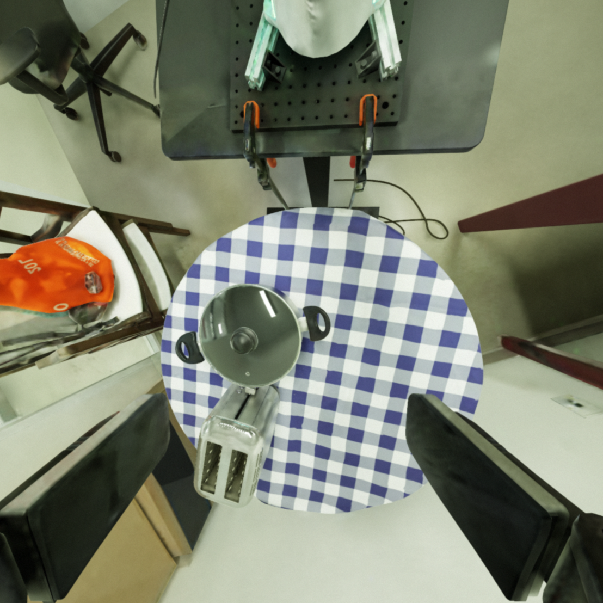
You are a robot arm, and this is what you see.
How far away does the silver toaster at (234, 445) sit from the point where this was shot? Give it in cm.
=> Maybe 42.0 centimetres.
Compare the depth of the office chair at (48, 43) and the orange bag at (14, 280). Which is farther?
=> The office chair, by depth.
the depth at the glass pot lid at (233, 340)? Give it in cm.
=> Estimated at 42.3 centimetres.
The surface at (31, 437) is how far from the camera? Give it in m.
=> The surface at (31, 437) sits about 0.747 metres away.
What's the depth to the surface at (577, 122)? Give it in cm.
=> About 107.3 centimetres.
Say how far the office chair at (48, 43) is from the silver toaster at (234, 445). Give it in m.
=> Approximately 1.728 metres.
